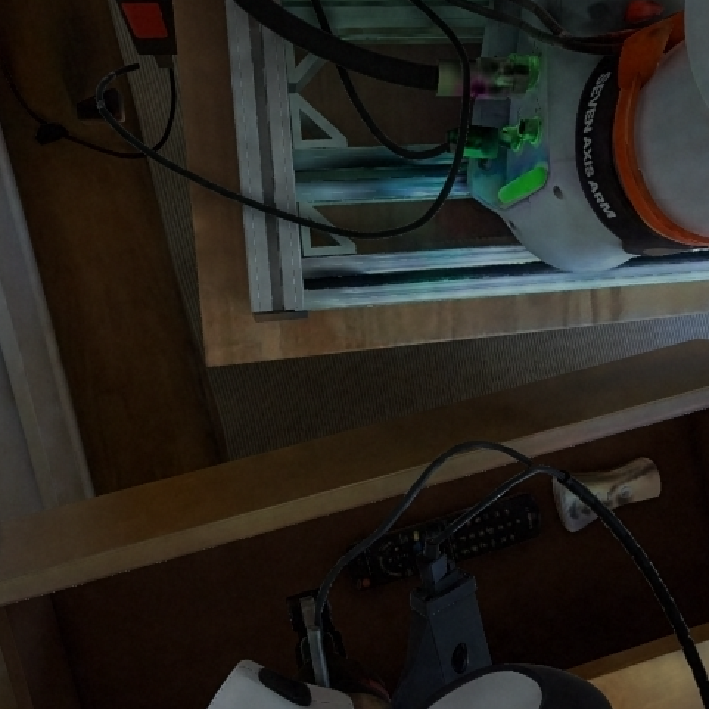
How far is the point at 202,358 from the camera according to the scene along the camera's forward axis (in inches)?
49.75

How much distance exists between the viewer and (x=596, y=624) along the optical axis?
81.7cm

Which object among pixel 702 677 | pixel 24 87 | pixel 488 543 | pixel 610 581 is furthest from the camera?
pixel 24 87

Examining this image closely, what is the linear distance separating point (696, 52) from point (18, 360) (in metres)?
1.04

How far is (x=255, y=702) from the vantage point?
37.9 centimetres

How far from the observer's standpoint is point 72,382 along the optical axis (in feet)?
4.07

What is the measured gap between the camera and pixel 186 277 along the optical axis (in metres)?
1.25

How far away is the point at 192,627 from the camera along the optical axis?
29.52 inches

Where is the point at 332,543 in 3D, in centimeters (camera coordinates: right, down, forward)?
(-2.3, 19.9, 76.5)

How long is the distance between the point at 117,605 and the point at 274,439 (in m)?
0.57

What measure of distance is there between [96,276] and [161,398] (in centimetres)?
23.6

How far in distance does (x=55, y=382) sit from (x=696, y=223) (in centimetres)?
109.3

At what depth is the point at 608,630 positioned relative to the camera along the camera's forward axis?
2.689 feet

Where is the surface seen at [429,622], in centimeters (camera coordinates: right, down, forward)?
(4.3, 15.3, 41.3)

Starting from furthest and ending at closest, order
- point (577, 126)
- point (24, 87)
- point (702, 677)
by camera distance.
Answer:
1. point (24, 87)
2. point (702, 677)
3. point (577, 126)

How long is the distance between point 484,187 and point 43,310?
932mm

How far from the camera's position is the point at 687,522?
32.46 inches

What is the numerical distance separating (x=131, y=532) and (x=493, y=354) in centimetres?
87.9

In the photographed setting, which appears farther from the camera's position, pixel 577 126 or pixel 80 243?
pixel 80 243

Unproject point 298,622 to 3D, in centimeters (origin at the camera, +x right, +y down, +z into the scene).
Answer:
(-3.8, 18.2, 49.3)

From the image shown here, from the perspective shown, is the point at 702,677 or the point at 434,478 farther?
the point at 434,478

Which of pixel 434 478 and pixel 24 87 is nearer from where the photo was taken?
pixel 434 478

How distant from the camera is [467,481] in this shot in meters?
0.78
